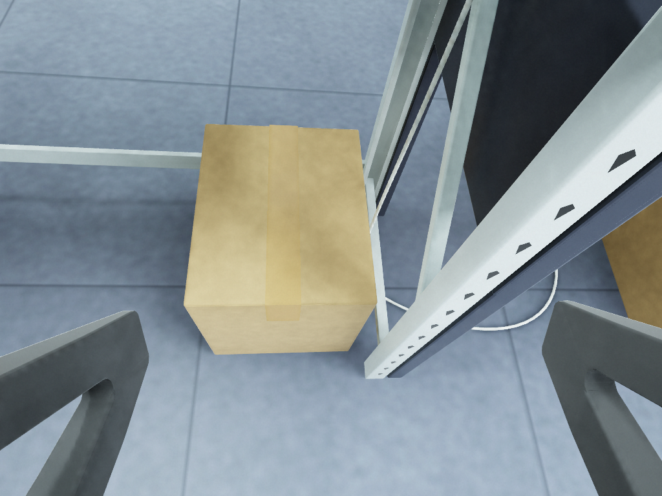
measured depth of the long whitish strip seen at (x=410, y=135) (centimeters)	51.2
camera depth of the point at (x=391, y=6) (centimeters)	135.5
viewer distance to the point at (x=189, y=98) (centimeters)	107.1
farther object (the point at (x=407, y=335) | the point at (x=653, y=408))	point at (x=653, y=408)
farther from camera (the point at (x=499, y=41) vs the point at (x=103, y=237))	point at (x=103, y=237)
the point at (x=103, y=197) distance from viewpoint (centimeters)	90.8
3D dist the point at (x=499, y=41) to the long whitish strip seen at (x=410, y=135) (centimeters)	14.9
